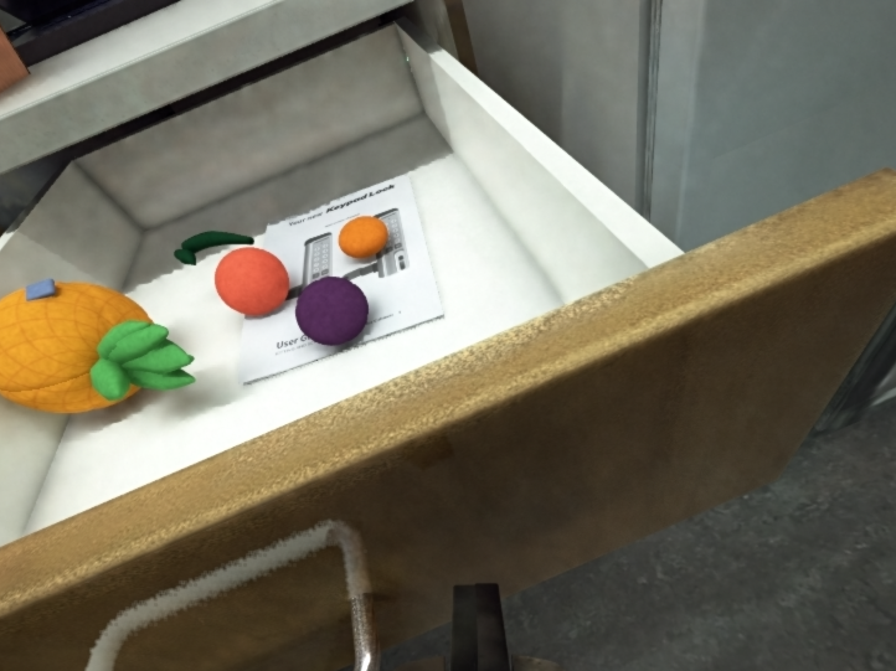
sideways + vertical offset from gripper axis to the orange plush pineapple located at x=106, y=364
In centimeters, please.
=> Left 22.4 centimeters; up 7.3 centimeters
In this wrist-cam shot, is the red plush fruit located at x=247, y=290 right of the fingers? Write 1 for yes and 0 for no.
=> 0
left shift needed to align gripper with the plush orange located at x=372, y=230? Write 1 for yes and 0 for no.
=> 1
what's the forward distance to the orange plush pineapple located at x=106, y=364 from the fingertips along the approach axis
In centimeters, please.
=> 15.1 centimeters
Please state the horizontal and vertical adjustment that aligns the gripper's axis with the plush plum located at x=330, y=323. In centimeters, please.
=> Left 9.1 centimeters; up 10.0 centimeters
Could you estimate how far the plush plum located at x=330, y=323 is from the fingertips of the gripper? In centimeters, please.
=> 21.3 centimeters
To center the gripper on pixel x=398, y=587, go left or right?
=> Left
